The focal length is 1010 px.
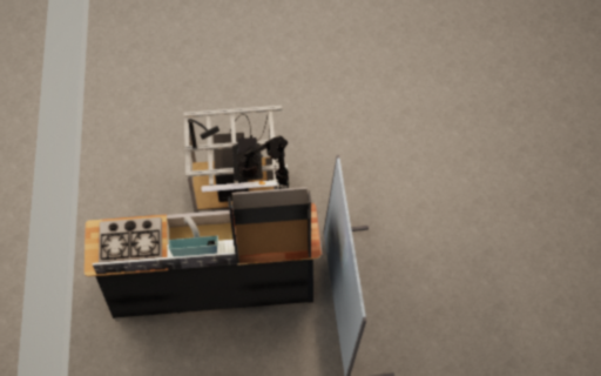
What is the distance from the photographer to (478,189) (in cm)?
545.9

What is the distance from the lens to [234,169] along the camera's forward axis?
4819mm

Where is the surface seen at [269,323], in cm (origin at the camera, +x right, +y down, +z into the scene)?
(-15.6, 67.8, 507.4)

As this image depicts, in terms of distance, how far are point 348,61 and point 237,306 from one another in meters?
1.663

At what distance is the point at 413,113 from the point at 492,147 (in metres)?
0.479

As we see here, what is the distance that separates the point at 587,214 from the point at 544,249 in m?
0.329

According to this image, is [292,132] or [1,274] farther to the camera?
[292,132]

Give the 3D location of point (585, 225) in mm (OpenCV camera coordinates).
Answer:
(1500, 195, 5346)

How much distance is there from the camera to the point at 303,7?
6108mm

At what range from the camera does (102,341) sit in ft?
16.510

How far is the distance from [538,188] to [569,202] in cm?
18.1

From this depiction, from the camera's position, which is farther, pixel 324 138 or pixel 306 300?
pixel 324 138

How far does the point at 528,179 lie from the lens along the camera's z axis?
18.013ft

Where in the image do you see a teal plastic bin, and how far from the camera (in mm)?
(186, 250), 4523 mm

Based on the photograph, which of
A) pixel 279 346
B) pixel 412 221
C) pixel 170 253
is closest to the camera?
pixel 170 253

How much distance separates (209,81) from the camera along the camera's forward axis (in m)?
5.834

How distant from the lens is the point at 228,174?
500.5cm

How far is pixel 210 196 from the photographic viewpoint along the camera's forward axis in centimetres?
525.1
